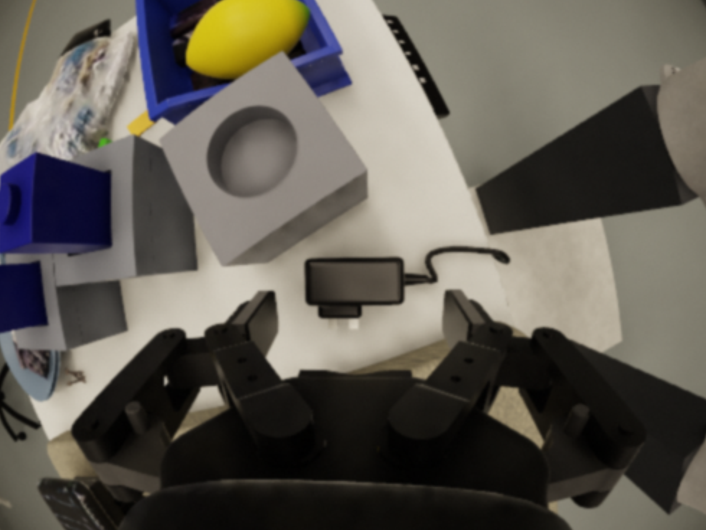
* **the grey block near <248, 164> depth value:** 182 mm
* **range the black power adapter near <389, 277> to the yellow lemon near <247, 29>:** 183 mm
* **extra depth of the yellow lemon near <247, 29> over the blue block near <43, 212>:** 50 mm
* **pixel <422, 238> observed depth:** 238 mm
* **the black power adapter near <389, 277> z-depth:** 190 mm
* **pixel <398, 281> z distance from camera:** 190 mm
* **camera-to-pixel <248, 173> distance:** 182 mm
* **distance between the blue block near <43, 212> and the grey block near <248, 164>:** 123 mm
